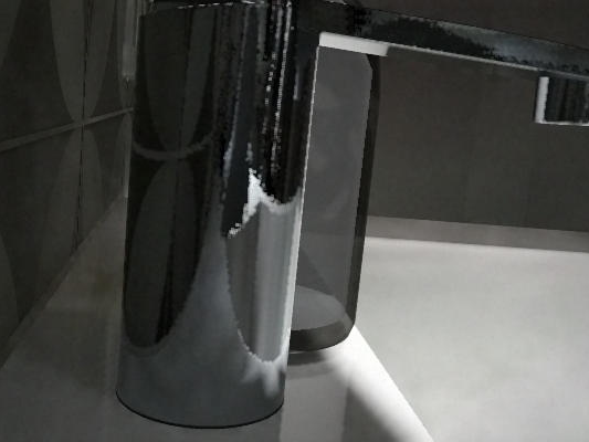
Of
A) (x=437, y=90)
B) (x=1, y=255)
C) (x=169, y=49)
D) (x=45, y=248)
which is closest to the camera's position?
(x=169, y=49)

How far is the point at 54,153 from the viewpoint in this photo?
0.938 feet

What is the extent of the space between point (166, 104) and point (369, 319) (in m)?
0.320

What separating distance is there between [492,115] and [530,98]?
8.7 cm

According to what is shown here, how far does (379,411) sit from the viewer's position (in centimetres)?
21.1

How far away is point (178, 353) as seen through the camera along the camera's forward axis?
0.185 meters

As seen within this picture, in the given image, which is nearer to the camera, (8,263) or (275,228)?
(275,228)

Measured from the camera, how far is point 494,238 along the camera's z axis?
546 millimetres

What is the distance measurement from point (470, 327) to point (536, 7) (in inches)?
45.93

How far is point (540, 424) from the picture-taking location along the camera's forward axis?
1.523ft

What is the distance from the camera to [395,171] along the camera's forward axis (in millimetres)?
1490

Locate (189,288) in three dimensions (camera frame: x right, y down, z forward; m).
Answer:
(-0.026, 0.017, 0.182)

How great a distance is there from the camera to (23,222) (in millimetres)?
240

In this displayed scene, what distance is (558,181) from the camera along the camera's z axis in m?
1.541

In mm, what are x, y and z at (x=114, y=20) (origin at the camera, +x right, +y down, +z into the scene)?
(-113, -126, 452)

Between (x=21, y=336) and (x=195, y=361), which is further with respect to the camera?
(x=21, y=336)

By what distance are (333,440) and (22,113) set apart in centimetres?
13.8
